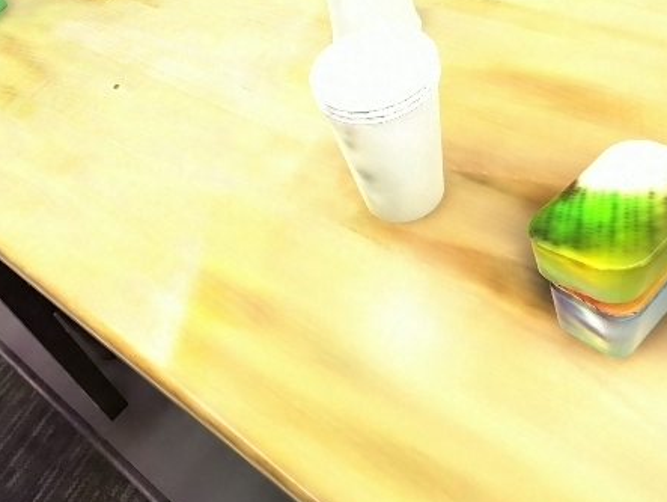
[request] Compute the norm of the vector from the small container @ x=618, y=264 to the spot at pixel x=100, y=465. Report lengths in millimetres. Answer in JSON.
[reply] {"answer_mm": 1412}
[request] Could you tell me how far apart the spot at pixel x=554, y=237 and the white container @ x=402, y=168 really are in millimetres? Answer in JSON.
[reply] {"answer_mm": 127}
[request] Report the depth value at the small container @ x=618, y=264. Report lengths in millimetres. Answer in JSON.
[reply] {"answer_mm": 372}
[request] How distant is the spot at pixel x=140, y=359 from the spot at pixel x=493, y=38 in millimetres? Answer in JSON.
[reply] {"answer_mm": 370}
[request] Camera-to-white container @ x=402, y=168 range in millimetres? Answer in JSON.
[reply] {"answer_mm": 490}
